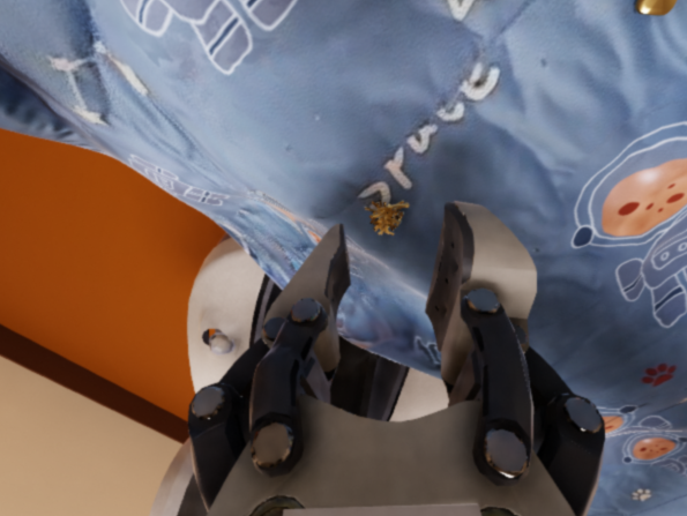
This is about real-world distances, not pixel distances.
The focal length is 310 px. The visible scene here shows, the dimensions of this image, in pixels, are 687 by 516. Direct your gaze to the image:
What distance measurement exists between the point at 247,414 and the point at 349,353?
658 millimetres

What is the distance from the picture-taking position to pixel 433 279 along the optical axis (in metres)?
0.126

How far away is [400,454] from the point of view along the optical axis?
0.061 m

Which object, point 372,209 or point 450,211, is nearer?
point 450,211

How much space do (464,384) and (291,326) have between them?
4.8 cm

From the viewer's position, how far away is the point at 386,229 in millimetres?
153

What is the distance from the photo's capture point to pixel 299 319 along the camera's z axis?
84 mm

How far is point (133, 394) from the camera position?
142.4 centimetres

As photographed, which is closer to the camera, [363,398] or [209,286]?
[209,286]

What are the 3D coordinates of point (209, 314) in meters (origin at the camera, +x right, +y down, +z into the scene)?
(-0.235, 0.101, 0.580)

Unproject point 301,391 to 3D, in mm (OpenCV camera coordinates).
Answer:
(-9, 31, 74)

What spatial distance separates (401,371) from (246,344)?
0.985ft

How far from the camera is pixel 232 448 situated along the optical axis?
7.2 centimetres

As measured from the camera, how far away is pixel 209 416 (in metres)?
0.078

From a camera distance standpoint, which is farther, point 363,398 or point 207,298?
point 363,398

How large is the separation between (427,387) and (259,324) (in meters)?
0.355

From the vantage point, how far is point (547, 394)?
0.075 meters

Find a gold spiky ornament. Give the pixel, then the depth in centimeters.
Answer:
(381, 214), 14.7 centimeters
